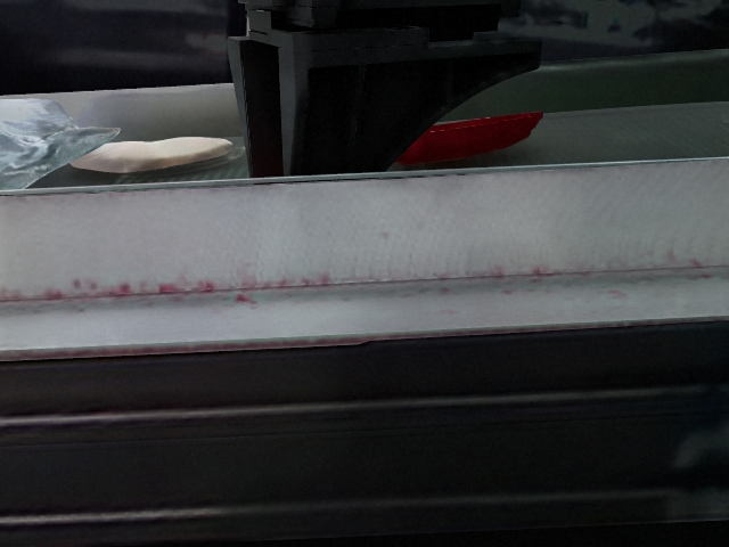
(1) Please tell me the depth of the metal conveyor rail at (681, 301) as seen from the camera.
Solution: 0.226 meters.
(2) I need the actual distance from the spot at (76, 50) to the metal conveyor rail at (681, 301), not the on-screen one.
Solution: 0.545 meters or so.
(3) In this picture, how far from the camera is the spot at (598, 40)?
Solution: The spot at (598, 40) sits about 0.667 meters away.
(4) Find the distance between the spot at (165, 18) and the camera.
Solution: 0.608 meters, roughly.
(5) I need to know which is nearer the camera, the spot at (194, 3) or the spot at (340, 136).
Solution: The closer one is the spot at (340, 136).
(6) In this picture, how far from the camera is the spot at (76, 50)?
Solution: Roughly 0.609 meters from the viewpoint.
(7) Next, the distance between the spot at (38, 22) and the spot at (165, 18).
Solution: Roughly 0.101 meters.
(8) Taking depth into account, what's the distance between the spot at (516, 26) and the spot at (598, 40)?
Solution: Close to 0.080 meters.
